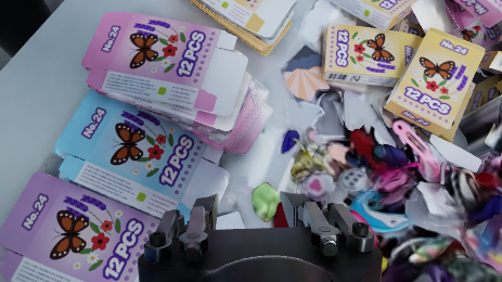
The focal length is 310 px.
### To point directly at point 401,271, which way does the arm need to shift in the wrist camera view, upward or downward?
Down

### To point directly at point 18,126, which way does the arm need to shift in the wrist camera view, upward or downward?
Up

### To point directly at point 89,252, which way does the arm need to shift in the wrist camera view, upward or downward?
Down

### Point 18,126: left or right of the hand?
Left

### Would a 40 millimetres advance of the TCP along its approach vector fall short of point 18,126?
Yes

### What forward advance puts the fingertips level with point 401,271? Spell it out.
Twelve millimetres

### Give the along-axis distance from the fingertip plane to point 89,252. Spell it out.
Fifteen millimetres

### Point 401,271 - right of the hand or not?
Yes

